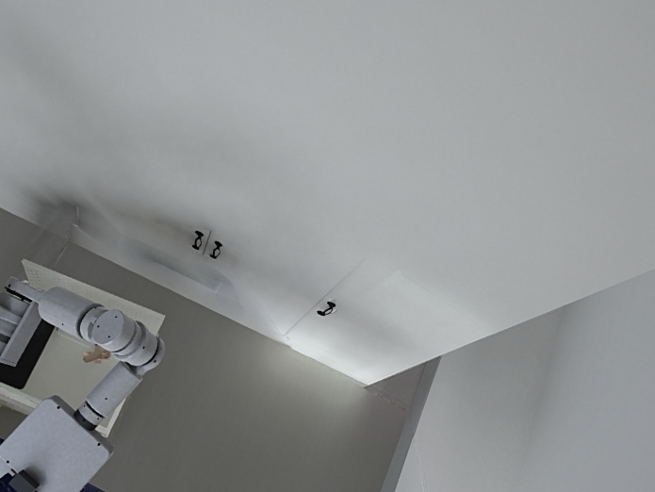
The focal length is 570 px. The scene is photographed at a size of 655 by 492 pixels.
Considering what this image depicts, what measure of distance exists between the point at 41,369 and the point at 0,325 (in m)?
0.578

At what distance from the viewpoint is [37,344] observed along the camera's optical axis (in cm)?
158.6

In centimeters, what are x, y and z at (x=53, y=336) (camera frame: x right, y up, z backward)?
(-82.1, -26.8, -162.6)

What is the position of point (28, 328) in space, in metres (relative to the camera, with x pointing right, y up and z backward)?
(-0.601, -0.164, -1.090)

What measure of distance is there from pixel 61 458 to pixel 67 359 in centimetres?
72.6

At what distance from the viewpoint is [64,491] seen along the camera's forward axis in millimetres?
955

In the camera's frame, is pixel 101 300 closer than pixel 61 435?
No

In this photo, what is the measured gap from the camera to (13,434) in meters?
0.952

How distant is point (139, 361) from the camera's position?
982 mm

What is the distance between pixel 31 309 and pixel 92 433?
0.284 metres

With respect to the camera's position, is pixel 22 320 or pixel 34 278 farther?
pixel 34 278

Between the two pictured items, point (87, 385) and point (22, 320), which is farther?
point (87, 385)

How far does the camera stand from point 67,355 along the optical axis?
162.2 centimetres

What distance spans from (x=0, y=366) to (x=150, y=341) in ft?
2.734

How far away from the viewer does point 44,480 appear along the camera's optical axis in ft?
3.123

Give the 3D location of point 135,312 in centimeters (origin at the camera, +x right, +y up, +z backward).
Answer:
(-55.9, -18.9, -158.1)

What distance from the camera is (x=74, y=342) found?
5.385 feet

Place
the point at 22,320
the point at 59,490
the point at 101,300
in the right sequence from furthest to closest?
the point at 101,300
the point at 22,320
the point at 59,490

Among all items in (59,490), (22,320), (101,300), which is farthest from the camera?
(101,300)

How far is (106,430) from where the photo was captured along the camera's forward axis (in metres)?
1.406

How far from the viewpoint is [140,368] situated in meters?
1.003

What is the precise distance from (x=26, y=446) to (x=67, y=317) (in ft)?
0.746

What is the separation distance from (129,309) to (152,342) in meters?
0.636
